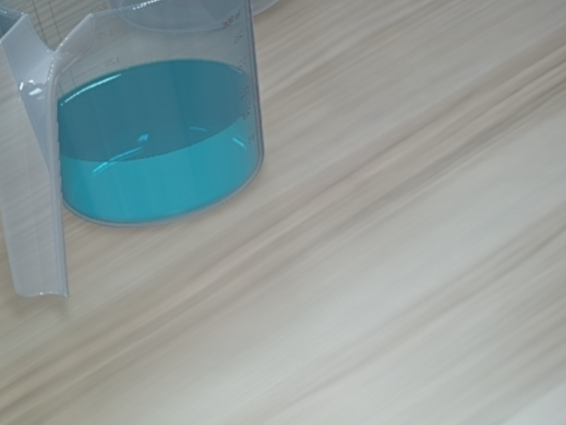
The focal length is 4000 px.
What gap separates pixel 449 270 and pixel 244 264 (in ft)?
0.240

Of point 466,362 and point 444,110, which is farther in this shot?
point 444,110

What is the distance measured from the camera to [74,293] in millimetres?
1327

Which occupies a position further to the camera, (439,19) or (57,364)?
(439,19)

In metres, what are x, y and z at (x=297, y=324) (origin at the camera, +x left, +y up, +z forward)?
(-0.004, -0.036, 1.279)

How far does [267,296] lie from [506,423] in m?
0.129

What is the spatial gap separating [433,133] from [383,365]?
159mm

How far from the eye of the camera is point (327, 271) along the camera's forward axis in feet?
4.290

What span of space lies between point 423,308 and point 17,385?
132 millimetres

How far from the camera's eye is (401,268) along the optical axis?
1300 millimetres

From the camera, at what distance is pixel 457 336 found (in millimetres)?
1252

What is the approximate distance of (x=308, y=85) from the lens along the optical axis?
143.8cm

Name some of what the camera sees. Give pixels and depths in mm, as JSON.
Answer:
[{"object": "clear measuring cup", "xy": [152, 129], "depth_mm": 1334}]

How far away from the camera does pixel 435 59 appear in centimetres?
143.7

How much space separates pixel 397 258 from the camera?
4.287 feet

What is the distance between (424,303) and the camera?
4.185 feet

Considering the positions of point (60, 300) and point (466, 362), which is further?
point (60, 300)

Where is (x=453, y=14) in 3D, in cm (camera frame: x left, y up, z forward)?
(-6.2, 7.3, 146.9)
